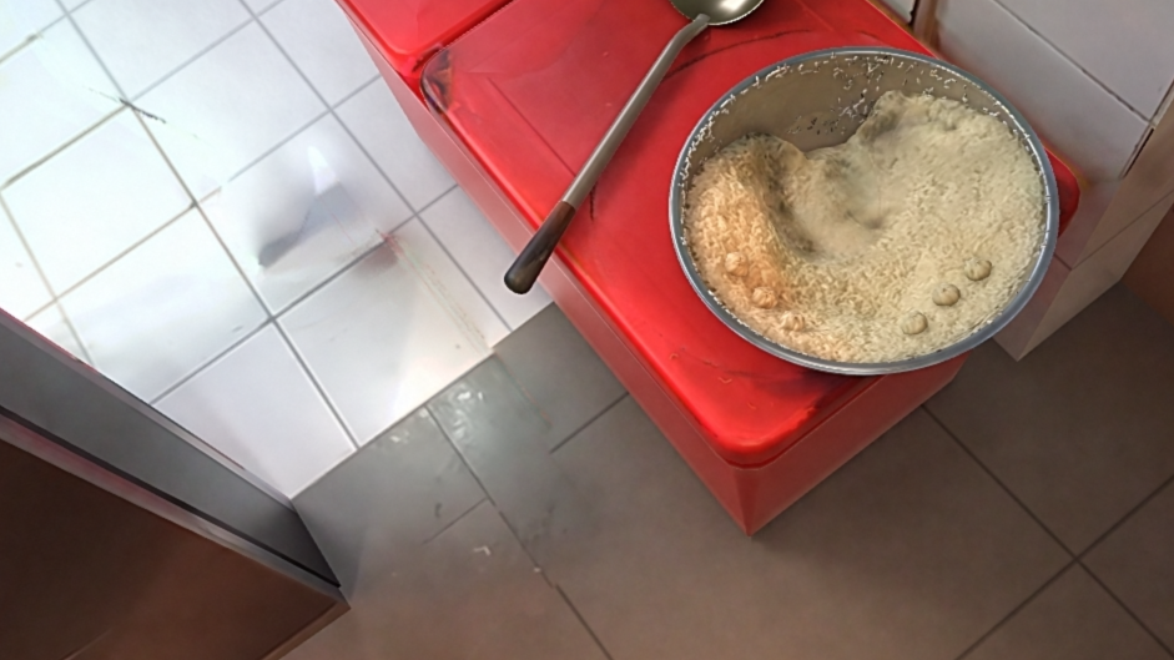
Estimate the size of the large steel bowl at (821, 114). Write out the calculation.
Real size ≈ 35.7 cm
Opposite edges: (668, 210), (1059, 210)
Apparent size = 1059 − 668 = 391 px
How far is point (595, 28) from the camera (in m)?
1.30
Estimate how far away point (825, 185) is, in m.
1.10
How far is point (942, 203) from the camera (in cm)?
103.7
